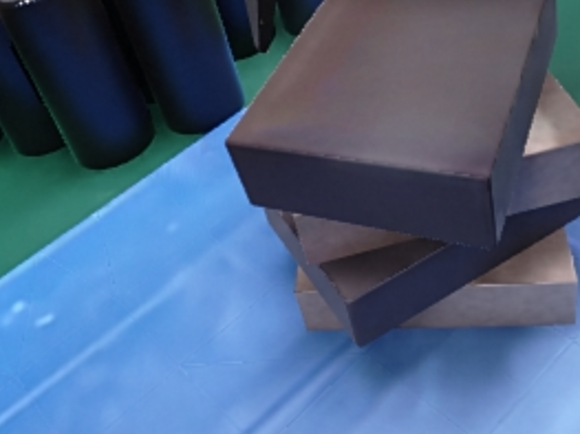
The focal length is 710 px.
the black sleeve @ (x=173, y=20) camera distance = 33.8 centimeters.
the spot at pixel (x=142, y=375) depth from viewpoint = 27.7 centimeters.
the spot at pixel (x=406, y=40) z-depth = 22.1 centimeters.
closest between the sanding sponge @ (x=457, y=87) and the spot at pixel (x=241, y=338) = The sanding sponge @ (x=457, y=87).
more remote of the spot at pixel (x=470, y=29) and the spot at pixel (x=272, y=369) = The spot at pixel (x=272, y=369).
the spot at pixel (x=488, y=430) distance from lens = 23.3 centimeters.
